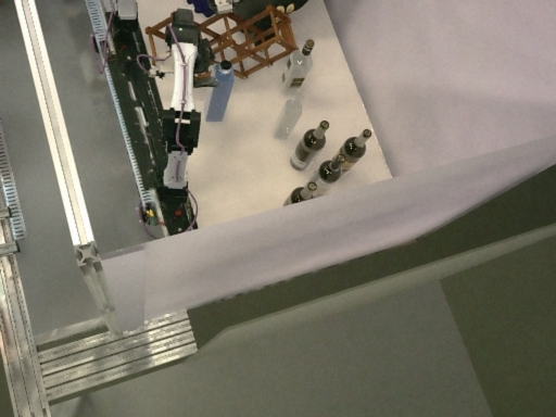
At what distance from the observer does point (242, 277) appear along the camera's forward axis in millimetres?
1500

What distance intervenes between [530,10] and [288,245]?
0.77 m

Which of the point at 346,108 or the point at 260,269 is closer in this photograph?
the point at 260,269

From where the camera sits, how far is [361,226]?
1.33 m

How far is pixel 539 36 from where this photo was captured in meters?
1.30

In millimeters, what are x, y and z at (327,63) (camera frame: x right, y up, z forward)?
(181, 532, 2105)

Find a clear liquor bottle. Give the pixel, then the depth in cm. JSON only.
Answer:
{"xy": [302, 63], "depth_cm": 184.2}

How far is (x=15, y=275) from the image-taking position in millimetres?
1655

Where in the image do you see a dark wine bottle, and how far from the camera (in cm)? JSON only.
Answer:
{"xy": [305, 147], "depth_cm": 178.1}

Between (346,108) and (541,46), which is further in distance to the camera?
(346,108)

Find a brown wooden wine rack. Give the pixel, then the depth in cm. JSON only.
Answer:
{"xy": [287, 32], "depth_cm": 192.9}

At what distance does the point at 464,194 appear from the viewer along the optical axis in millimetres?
1391

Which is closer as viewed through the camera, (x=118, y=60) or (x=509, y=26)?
(x=509, y=26)

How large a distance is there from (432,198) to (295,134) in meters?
0.79

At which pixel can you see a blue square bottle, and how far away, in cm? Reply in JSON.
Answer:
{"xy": [217, 109], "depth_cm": 184.4}

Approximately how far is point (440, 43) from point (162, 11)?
0.97 metres

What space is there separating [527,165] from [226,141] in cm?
97.7

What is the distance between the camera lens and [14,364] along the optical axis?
157.3 centimetres

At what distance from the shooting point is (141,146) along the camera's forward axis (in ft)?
6.06

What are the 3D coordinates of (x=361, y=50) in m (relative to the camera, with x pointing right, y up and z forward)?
(0.299, 0.569, 2.068)

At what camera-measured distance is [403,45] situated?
71.36 inches

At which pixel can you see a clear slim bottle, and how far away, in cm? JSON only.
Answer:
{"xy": [286, 123], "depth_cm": 184.5}
